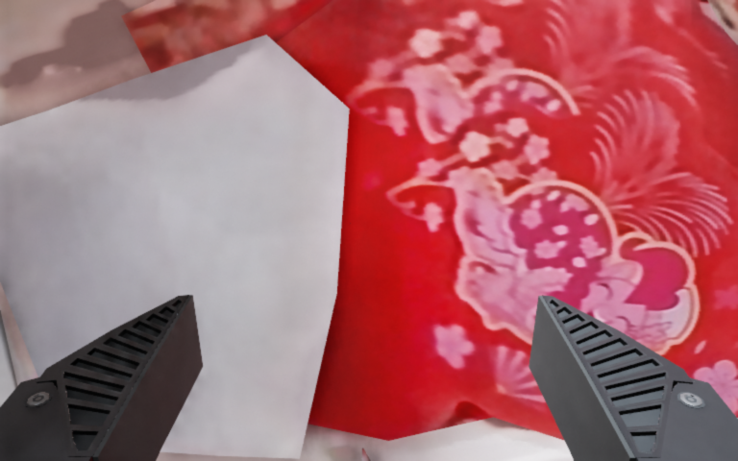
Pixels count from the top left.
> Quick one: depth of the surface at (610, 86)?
25.5 cm
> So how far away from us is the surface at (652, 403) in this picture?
12.5 cm
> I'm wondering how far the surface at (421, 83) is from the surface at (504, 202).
7.2 cm
